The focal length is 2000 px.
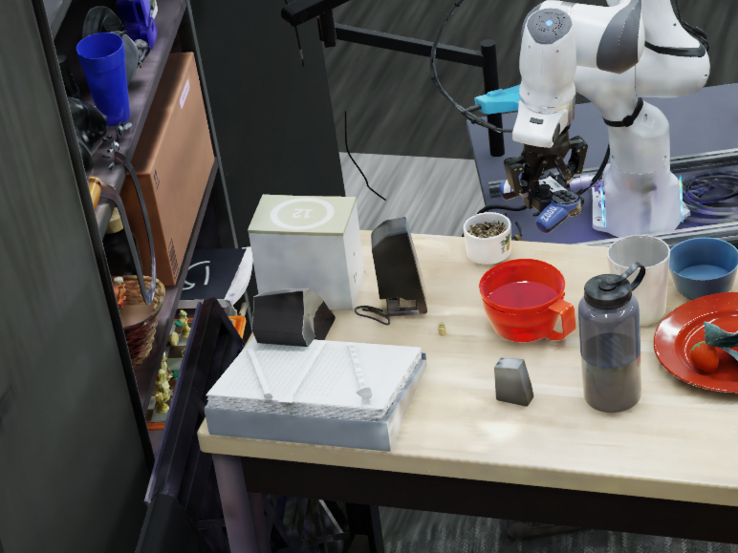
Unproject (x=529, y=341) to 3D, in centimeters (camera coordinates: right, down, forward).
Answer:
(25.5, 10.3, 317.7)

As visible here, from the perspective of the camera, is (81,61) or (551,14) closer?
(551,14)

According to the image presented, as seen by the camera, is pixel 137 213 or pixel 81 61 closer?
pixel 81 61

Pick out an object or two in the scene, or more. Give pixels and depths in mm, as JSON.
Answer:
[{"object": "red container", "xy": [517, 285], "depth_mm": 3244}, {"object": "translucent water bottle", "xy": [608, 365], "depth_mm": 2955}, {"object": "white papers", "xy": [334, 384], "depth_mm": 3039}]

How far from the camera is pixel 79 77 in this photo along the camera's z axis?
149.51 inches

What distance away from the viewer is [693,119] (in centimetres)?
406.6

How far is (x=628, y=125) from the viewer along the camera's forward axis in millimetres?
3603

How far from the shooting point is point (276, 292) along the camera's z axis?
3.149m

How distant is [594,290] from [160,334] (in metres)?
1.098

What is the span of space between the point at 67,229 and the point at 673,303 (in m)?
0.983

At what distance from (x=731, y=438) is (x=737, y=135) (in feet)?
3.970

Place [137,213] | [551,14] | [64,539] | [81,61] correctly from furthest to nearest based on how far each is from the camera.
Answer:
[137,213], [81,61], [64,539], [551,14]

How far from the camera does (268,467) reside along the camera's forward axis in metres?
3.091

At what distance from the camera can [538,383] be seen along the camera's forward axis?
3.090 m

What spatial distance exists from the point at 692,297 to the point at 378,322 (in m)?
0.512

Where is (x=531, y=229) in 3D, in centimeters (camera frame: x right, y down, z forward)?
(31.1, -8.9, 380.9)

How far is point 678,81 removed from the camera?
11.599 ft

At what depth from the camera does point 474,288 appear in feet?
10.896
